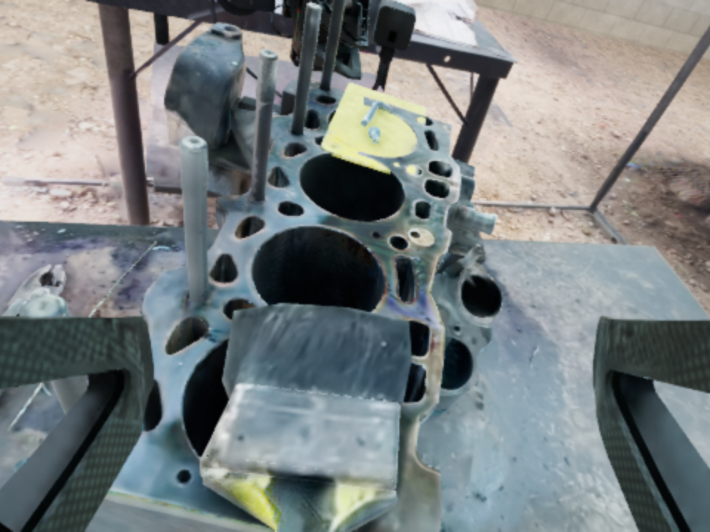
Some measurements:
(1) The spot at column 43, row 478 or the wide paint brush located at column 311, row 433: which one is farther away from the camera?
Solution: The wide paint brush located at column 311, row 433 is farther.
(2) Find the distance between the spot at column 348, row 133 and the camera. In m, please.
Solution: 0.38 m.
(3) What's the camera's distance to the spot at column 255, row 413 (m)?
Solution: The depth is 0.20 m.
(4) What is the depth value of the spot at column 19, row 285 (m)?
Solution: 0.52 m, roughly.
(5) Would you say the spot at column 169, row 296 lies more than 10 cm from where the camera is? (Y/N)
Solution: Y.
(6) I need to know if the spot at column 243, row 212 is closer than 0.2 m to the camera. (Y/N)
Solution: N.
